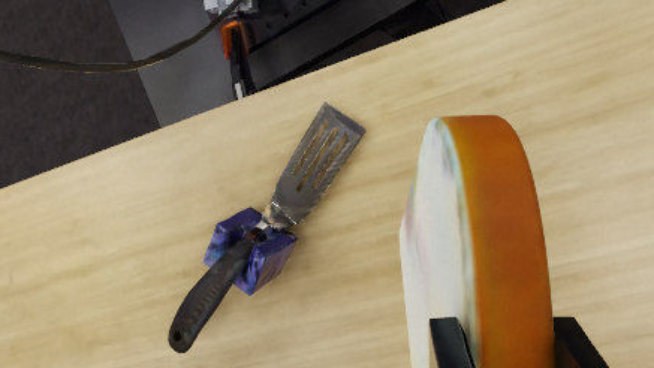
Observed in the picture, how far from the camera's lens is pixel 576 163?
1.516 ft

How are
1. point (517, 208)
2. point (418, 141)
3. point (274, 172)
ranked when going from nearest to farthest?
point (517, 208) < point (418, 141) < point (274, 172)

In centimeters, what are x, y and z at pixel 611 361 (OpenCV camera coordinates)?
(20.0, 12.5, 45.2)

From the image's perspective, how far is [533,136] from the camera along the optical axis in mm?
475

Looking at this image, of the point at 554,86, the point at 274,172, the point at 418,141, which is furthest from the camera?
the point at 274,172

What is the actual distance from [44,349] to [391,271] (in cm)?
36.7

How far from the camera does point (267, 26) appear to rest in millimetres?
792

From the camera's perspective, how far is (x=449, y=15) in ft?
3.68

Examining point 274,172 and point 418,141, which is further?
point 274,172

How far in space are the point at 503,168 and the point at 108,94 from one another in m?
1.79

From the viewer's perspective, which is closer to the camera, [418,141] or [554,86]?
[554,86]

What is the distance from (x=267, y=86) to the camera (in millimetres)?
810

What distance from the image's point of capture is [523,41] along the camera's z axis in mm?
478

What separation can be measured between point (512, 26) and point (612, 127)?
0.335 ft

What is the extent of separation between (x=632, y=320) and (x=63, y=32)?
1.78m

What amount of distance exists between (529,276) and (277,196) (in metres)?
0.41

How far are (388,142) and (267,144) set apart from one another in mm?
106

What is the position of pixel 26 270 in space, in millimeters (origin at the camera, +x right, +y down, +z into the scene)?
(-289, 84, 679)

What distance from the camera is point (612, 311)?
452mm

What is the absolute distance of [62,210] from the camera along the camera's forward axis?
0.66 meters

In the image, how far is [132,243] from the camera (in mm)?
625

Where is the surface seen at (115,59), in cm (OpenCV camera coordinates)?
(-53.9, -31.9, 182.4)

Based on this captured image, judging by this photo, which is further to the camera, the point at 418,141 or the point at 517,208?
the point at 418,141
